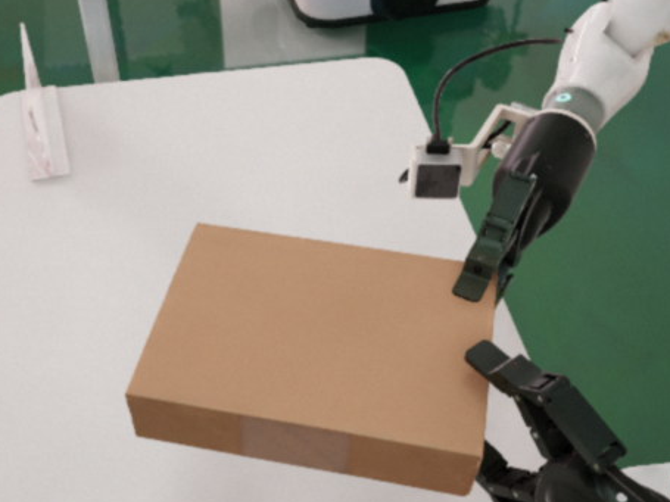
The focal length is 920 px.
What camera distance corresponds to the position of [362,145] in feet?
3.98

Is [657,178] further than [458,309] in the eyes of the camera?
Yes

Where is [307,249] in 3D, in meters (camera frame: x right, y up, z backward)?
(-0.022, 0.001, -0.720)

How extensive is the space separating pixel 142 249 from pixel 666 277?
1340mm

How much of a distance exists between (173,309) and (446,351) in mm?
201

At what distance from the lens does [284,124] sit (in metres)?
1.24

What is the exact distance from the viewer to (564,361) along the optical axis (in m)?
1.85

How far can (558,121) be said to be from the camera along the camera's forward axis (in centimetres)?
82.6

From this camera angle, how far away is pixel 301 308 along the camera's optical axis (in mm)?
677

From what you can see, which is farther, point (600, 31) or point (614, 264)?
point (614, 264)

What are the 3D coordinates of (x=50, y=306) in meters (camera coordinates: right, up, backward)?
(-0.311, -0.061, -1.000)

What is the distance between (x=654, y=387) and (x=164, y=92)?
1.11 meters

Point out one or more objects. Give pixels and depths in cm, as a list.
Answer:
- card stand [43,162]: 116.8 cm
- small brown cardboard box [239,303]: 68.0 cm

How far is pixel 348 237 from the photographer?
3.570 ft

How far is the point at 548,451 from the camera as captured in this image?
1.923 feet

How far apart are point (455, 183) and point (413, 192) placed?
39 mm

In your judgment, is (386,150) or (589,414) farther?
(386,150)

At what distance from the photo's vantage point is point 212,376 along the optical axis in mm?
633
